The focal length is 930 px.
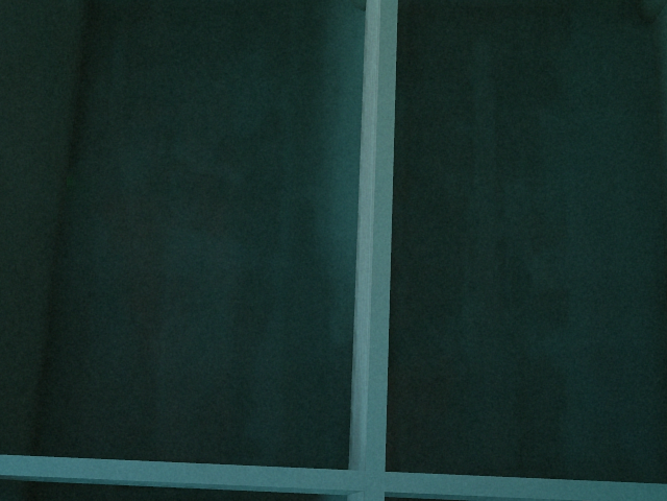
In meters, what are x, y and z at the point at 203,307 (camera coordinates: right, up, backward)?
(-0.025, -0.011, -0.177)

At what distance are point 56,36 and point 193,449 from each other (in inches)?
3.17

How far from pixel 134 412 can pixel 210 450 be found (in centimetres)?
1.6

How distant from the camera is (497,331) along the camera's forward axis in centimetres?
17.6

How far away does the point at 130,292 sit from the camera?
17.8 cm

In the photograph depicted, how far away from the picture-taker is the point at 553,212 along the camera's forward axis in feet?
0.598

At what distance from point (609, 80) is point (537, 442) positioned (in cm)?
7.5

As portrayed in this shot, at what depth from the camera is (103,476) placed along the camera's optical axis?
9.5 cm

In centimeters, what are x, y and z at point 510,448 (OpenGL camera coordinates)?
(3.2, -3.6, -17.1)

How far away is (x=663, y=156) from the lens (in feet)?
0.601

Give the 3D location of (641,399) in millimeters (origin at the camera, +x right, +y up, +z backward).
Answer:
(57, -28, -173)

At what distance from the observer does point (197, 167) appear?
0.604 feet

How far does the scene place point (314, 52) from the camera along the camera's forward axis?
19.1cm

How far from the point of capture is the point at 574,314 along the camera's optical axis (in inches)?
6.97

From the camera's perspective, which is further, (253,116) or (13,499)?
(253,116)

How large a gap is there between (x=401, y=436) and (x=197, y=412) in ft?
0.124

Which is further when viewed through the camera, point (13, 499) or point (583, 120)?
point (583, 120)

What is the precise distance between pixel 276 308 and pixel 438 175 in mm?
41

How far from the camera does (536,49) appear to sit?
7.54 inches
